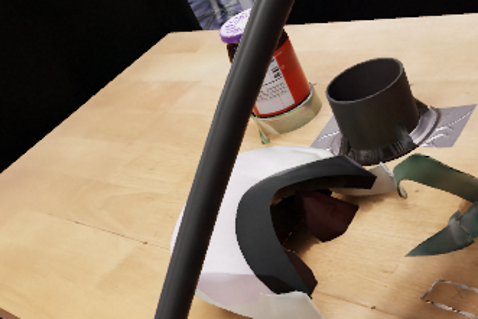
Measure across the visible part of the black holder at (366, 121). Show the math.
True size ≈ 13.5 cm
Edge pixels: (325, 92), (456, 139)
Apparent size = √((456 − 325)² + (139 − 92)²) = 139 px
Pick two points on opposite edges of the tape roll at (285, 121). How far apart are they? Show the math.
True size ≈ 8.1 cm
Edge pixels: (258, 129), (320, 97)
Apparent size = √((320 − 258)² + (129 − 97)²) = 70 px
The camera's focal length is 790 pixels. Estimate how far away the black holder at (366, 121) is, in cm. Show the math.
Distance from the camera = focal length × true size / apparent size = 790 × 13.5 / 139 = 76.7 cm
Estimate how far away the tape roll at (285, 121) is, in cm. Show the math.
Distance from the camera = focal length × true size / apparent size = 790 × 8.1 / 70 = 91.4 cm
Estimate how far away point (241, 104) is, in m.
0.10
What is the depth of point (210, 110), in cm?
105.4
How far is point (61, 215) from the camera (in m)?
1.01
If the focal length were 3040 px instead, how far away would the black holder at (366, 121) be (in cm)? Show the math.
Distance from the camera = focal length × true size / apparent size = 3040 × 13.5 / 139 = 295.3 cm
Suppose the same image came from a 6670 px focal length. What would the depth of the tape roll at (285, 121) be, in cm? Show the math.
Distance from the camera = focal length × true size / apparent size = 6670 × 8.1 / 70 = 771.8 cm
